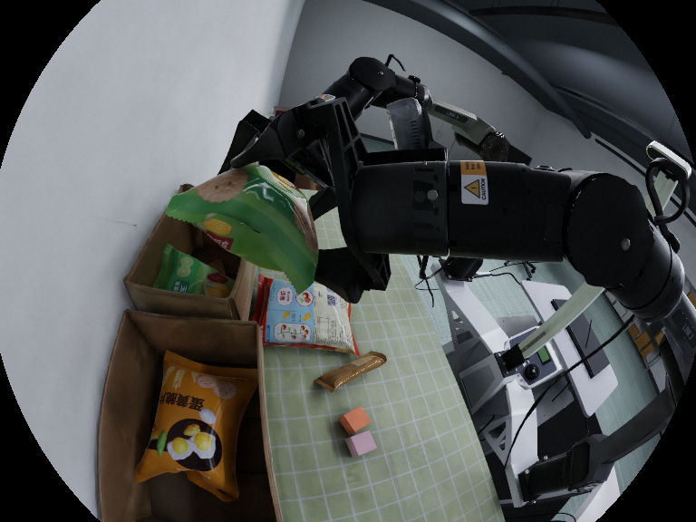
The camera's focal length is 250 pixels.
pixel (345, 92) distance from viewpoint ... 0.245 m
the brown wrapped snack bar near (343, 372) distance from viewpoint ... 0.410 m
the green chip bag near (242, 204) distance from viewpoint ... 0.158 m
